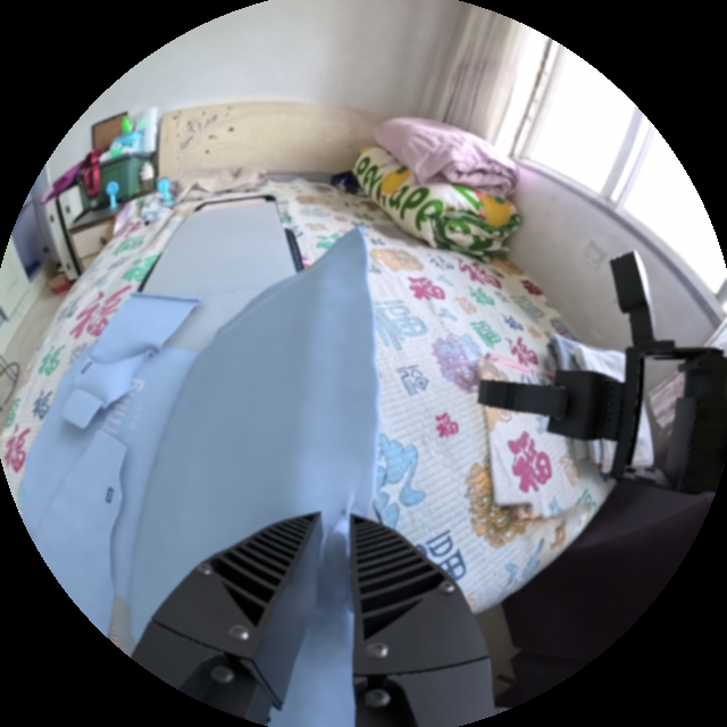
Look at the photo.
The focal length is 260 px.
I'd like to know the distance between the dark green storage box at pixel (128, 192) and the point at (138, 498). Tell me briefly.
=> Roughly 1722 millimetres.
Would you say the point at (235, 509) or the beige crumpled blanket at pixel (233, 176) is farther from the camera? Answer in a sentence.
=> My answer is the beige crumpled blanket at pixel (233, 176).
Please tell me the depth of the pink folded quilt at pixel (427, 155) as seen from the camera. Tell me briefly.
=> 749 millimetres.
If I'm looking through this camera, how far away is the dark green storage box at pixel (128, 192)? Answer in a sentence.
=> The dark green storage box at pixel (128, 192) sits about 826 millimetres away.
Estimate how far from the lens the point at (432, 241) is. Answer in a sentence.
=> Its depth is about 907 millimetres.
